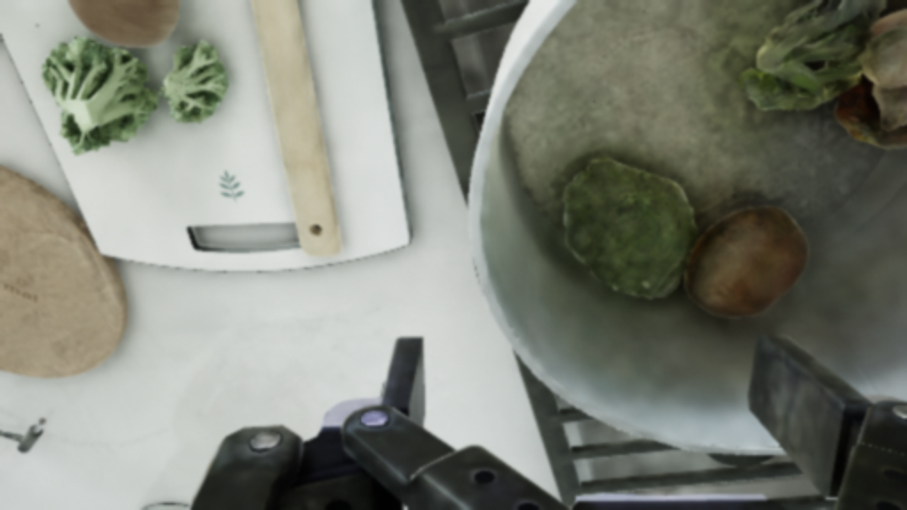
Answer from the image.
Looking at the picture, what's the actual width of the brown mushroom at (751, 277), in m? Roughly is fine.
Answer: 0.05 m.
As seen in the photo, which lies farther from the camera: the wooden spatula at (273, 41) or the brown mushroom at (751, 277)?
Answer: The wooden spatula.
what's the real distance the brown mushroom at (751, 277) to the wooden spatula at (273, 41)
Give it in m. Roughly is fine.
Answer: 0.26 m.
